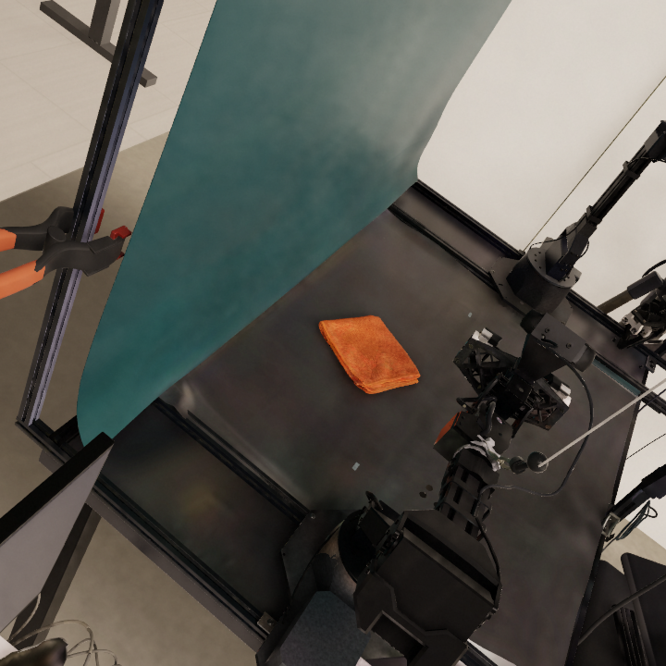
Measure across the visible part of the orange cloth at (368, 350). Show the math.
True span ≈ 15.6 cm
Endpoints: (347, 318), (393, 388)
Span in pixels = √((393 - 347)² + (388 - 318)²) = 84 px
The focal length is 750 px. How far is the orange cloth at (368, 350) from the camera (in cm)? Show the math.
Depth = focal length × true span / span in pixels = 750 × 15.6 / 84 = 139.3 cm
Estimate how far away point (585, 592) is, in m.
1.186
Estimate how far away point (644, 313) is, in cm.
163.9
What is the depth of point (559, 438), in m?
1.421
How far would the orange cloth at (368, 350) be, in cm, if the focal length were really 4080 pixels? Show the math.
Depth = focal length × true span / span in pixels = 4080 × 15.6 / 84 = 757.7 cm
